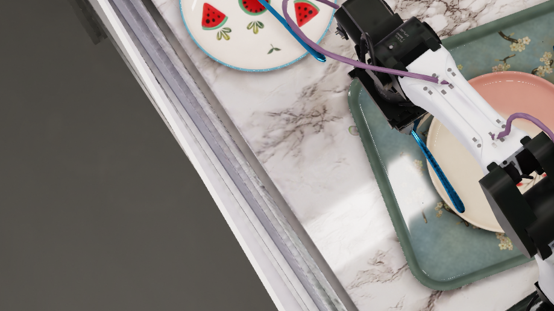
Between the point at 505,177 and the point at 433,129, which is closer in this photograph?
the point at 505,177

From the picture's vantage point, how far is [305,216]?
2.915m

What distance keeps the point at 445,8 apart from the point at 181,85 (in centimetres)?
36.0

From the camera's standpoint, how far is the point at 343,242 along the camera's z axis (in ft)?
9.537

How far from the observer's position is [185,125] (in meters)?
2.996

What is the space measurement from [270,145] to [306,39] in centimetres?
37.6

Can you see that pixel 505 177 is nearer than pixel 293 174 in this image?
Yes

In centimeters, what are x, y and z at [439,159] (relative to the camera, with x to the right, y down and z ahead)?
(20.8, 0.5, 290.6)

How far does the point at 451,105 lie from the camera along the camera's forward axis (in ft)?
8.290

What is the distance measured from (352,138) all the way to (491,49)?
0.214 metres

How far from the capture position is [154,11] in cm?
304.8

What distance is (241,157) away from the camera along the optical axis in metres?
2.945

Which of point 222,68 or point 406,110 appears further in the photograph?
point 222,68

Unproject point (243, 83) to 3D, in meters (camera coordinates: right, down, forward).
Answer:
(-0.044, -0.093, 2.948)

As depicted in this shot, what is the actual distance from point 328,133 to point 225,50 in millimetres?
173

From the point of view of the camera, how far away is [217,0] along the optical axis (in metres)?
2.962

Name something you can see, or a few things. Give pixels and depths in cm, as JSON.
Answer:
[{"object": "blue fork", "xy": [431, 161], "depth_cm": 285.1}]

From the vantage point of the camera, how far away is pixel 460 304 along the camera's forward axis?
2887mm
